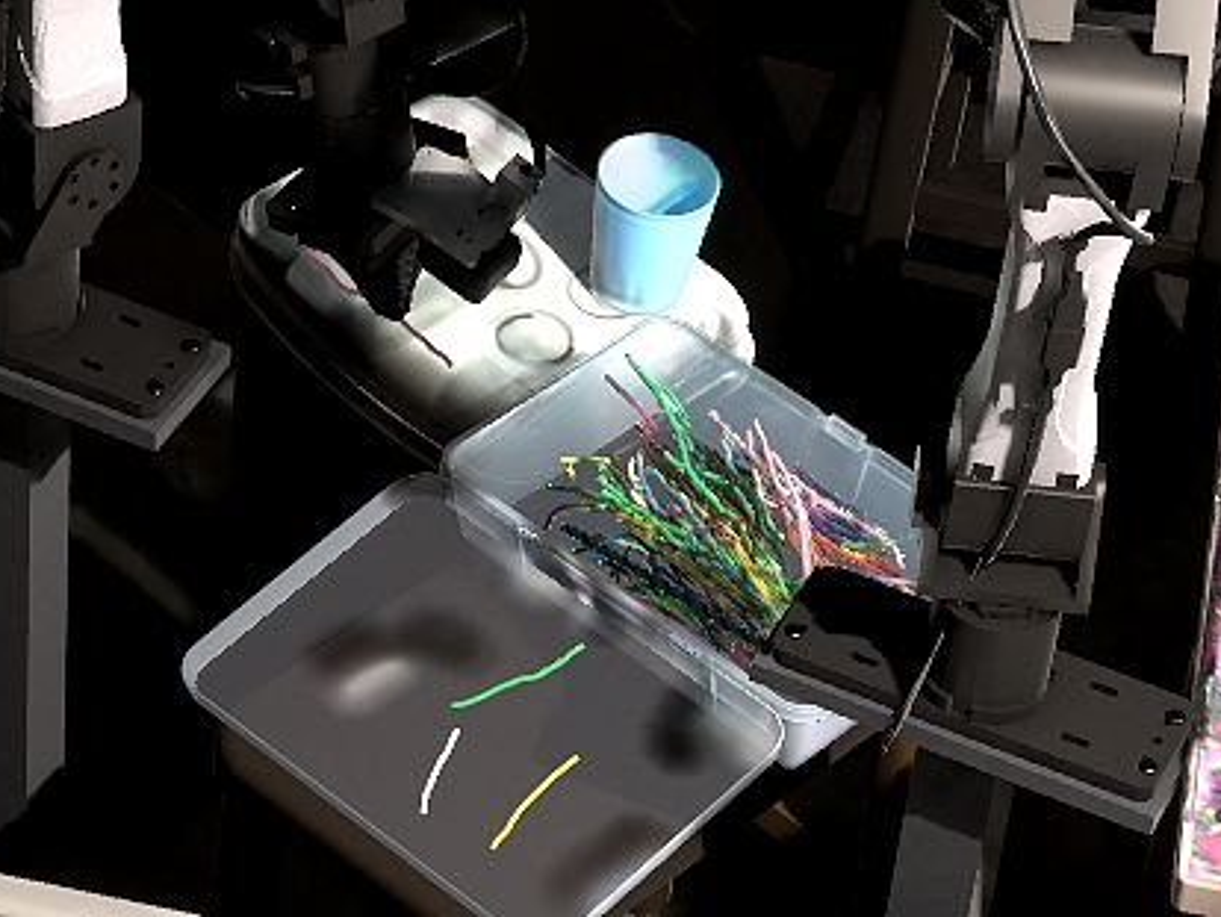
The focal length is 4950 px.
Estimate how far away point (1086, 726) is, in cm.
238.1
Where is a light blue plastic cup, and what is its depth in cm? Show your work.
Pixel: (632, 213)
Opposite edges: (648, 315), (660, 136)
Size in the image = √((660 - 648)² + (315 - 136)²) = 179 px
Physical size ≈ 10.6 cm
Distance from the camera = focal length · physical size / size in the image = 4950 · 10.6 / 179 = 293.1 cm
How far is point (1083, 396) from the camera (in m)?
2.263
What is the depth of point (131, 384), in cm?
252.8
